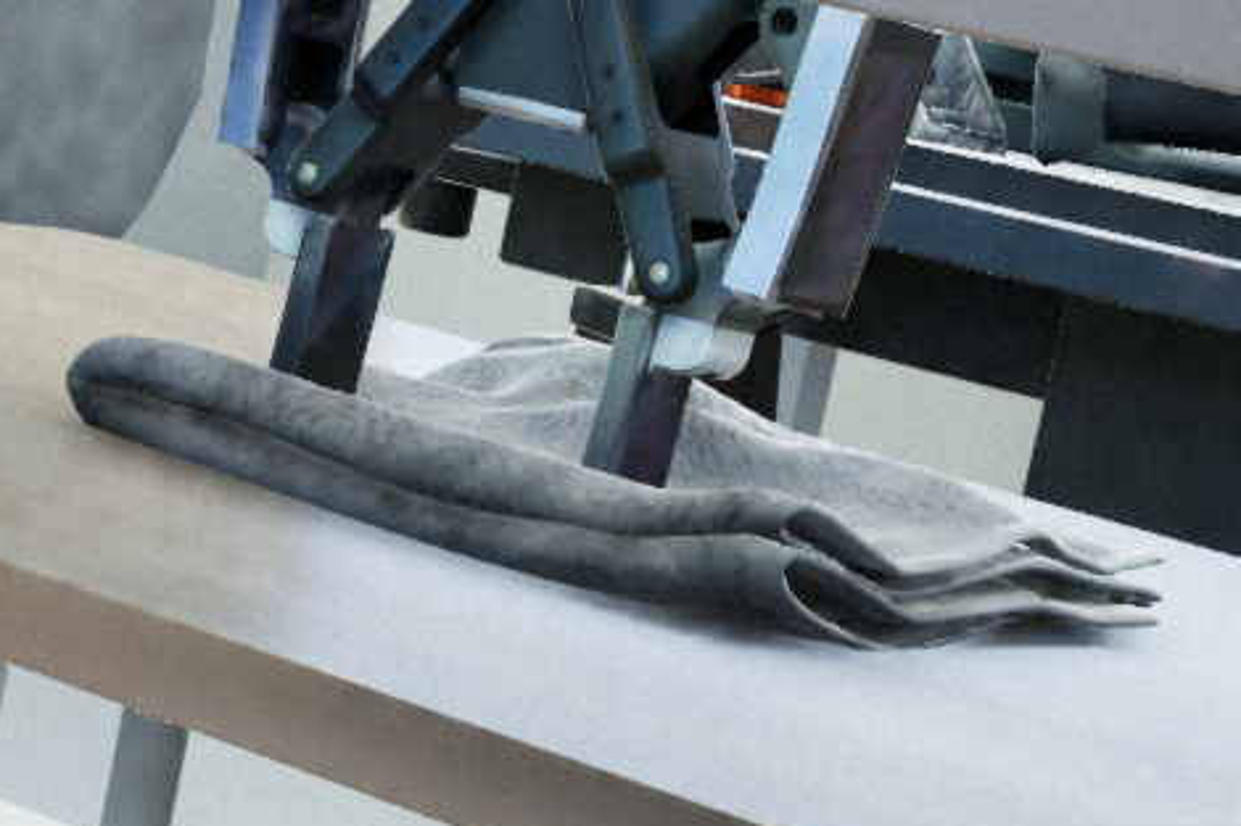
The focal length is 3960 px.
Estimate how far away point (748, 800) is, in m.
0.56
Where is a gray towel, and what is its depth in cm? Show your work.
Location: (930, 555)
Edges: (131, 335), (1147, 625)
Span in pixels = sqrt((1147 - 131)^2 + (625 - 335)^2) = 1057 px
True span ≈ 20.8 cm
Depth = focal length * true span / span in pixels = 3960 * 20.8 / 1057 = 77.9 cm
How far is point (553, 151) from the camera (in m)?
1.20
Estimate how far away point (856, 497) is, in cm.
76.9
